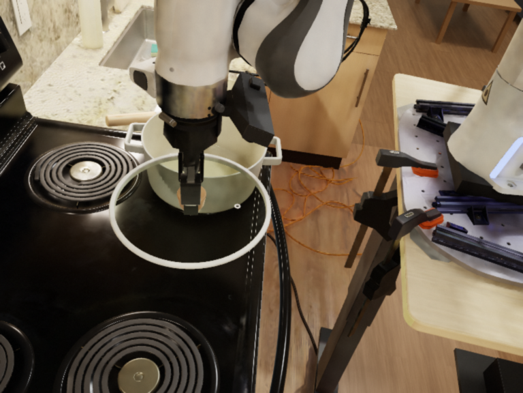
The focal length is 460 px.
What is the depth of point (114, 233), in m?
0.853
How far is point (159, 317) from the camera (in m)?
0.734
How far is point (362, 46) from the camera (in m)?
2.081
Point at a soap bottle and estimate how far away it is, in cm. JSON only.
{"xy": [85, 9], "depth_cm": 139.2}
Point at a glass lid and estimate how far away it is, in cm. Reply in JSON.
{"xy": [229, 200], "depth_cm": 73.1}
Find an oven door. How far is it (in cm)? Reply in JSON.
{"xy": [283, 361], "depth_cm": 77.9}
